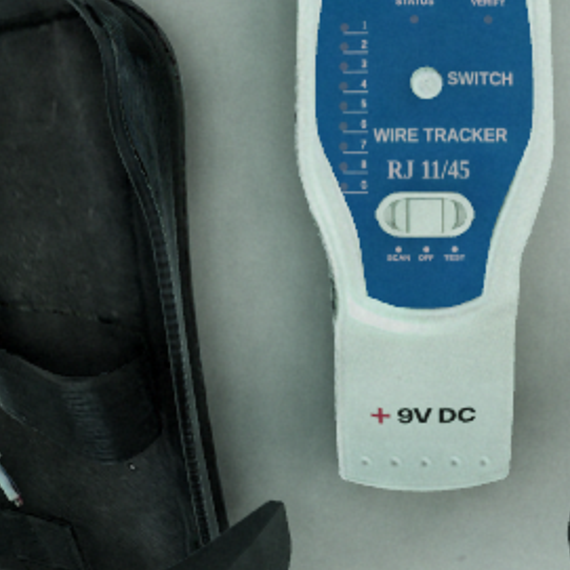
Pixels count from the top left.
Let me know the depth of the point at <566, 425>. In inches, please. 5.3
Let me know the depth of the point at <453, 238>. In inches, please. 3.9
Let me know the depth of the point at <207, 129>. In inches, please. 5.3
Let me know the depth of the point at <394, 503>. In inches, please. 6.0
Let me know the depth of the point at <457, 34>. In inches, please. 3.5
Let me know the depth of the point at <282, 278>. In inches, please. 5.5
